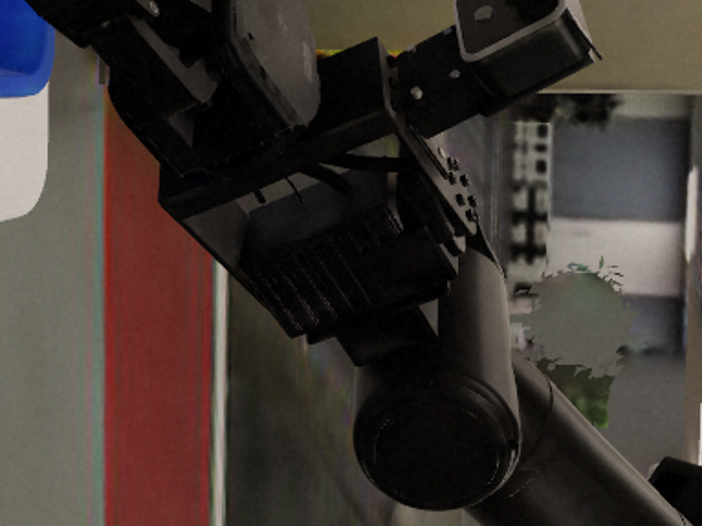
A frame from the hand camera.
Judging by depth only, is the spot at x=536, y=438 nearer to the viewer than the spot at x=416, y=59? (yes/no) No
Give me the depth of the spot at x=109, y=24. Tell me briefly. Its depth is about 343 mm.
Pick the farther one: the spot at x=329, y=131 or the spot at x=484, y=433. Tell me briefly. It's the spot at x=484, y=433.
